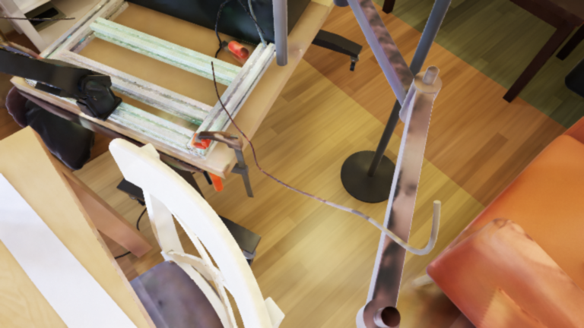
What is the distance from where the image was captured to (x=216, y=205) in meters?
1.504

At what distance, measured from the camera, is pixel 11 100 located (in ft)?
5.251

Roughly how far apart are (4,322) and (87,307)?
13.5 centimetres

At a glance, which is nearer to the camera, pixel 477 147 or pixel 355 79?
pixel 477 147

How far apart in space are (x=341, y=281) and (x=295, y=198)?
1.267ft

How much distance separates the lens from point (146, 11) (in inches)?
39.15

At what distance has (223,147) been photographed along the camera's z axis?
77.3 cm

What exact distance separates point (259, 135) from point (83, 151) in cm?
76.2

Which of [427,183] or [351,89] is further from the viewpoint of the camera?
[351,89]

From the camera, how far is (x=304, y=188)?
1545 millimetres

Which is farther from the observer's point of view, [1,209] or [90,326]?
[1,209]

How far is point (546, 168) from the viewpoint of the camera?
3.550 feet

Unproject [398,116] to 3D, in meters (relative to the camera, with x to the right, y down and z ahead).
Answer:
(0.344, -0.154, 1.146)

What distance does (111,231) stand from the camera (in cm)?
114.8

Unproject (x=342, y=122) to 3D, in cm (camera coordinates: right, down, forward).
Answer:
(24.6, -20.2, 171.9)

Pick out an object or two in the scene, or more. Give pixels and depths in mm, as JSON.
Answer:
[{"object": "orange-red clamp", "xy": [238, 55], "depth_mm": 880}, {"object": "white chair", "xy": [175, 305], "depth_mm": 847}]

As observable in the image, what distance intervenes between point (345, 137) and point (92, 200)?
3.573 ft

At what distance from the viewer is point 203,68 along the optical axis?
843mm
